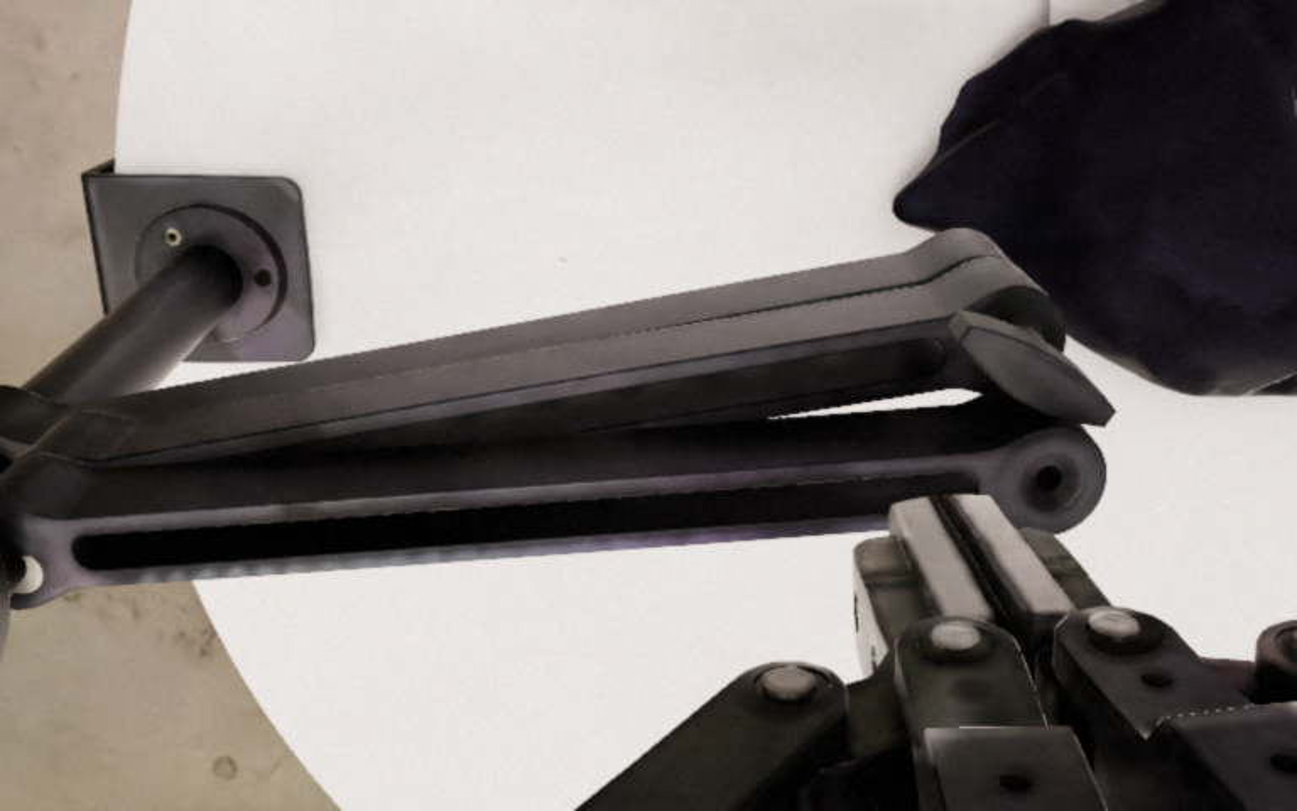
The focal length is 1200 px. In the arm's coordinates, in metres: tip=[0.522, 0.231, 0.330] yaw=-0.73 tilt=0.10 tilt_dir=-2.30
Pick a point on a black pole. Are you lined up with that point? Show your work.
Black pole: pixel (223, 237)
Going straight down, the gripper lands at: (743, 126)
Offset right in the picture ≈ -0.204 m
Offset up in the picture ≈ -0.022 m
Picture right, in the arm's axes = (cos(yaw), sin(yaw)) = (cos(-0.73), sin(-0.73)) = (0.745, -0.667)
Picture up, in the arm's axes = (-sin(yaw), cos(yaw)) = (0.667, 0.745)
Move = offset right · picture right + offset up · picture up = -0.204 · (0.745, -0.667) + (-0.022) · (0.667, 0.745) = (-0.167, 0.120) m
New position = tip + move = (0.522, 0.231) + (-0.167, 0.120) = (0.355, 0.351) m
Length of the move = √((-0.167)² + 0.120²) = 0.206 m
Lined up (within 0.02 m)? 0.206 ≥ 0.02, so no
